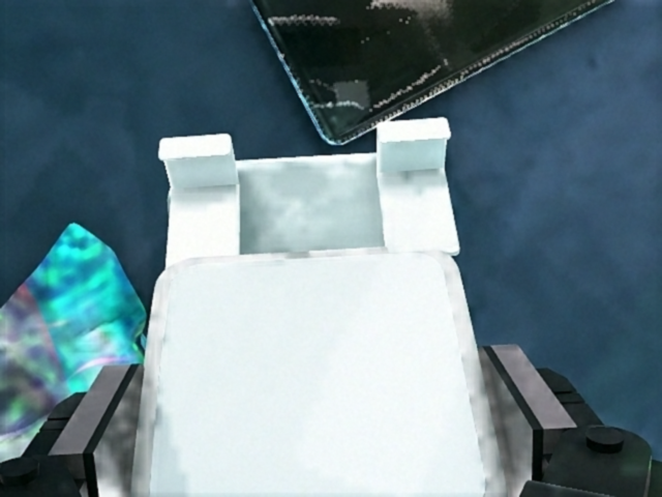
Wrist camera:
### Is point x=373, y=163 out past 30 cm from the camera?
Nope

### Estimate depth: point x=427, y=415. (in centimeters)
14.2 cm.

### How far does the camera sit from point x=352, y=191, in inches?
Somewhere near 7.6 in.

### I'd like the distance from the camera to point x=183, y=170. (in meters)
It's about 0.182 m away.

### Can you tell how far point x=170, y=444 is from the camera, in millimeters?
Roughly 140 mm.

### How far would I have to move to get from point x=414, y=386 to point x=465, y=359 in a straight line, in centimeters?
The distance is about 1.2 cm.

